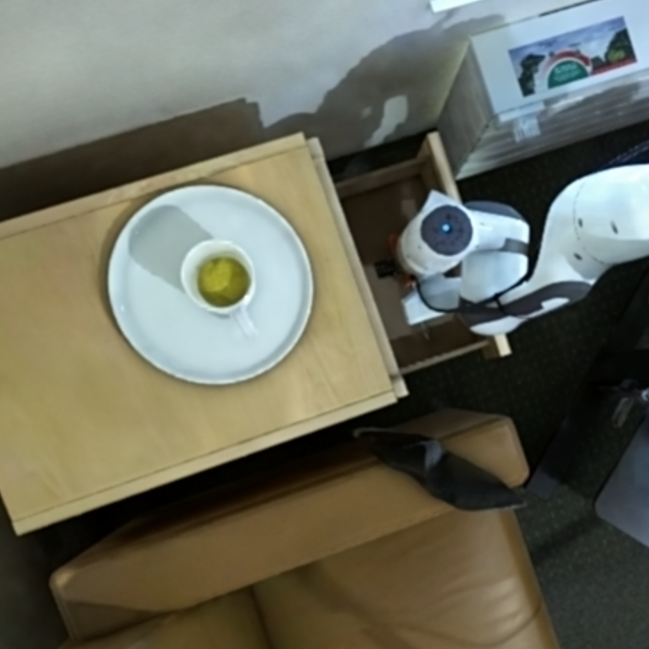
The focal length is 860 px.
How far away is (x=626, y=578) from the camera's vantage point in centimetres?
195.5

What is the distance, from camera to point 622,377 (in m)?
1.707

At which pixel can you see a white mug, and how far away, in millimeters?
(189, 264), 1165 millimeters

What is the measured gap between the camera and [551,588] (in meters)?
1.952

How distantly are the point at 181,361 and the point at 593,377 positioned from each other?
103.5 cm

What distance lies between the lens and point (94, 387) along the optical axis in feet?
4.069

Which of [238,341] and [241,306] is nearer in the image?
[241,306]

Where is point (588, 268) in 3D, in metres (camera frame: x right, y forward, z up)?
(0.328, 1.054, 0.069)

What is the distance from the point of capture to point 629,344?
193.6 cm

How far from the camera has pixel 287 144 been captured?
1265 millimetres

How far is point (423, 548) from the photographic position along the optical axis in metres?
1.508

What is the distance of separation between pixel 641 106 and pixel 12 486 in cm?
130.7

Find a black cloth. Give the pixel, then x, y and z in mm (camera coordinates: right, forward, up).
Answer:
(429, 459), at (152, 1226, -196)

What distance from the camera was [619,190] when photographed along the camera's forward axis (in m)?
0.957

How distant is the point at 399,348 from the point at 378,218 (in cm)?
23.1

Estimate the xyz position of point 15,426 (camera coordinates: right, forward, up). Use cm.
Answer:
(-40.5, 123.5, -14.4)

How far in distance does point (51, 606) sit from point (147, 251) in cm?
86.6
